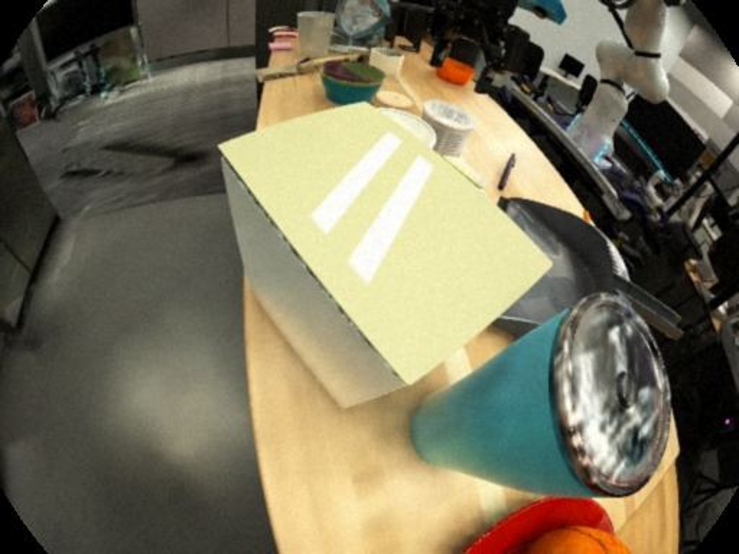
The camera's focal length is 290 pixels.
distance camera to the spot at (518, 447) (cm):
8.7
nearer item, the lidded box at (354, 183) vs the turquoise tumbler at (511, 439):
turquoise tumbler
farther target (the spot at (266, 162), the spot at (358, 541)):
spot at (358, 541)
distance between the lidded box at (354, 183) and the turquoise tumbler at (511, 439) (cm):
12.6
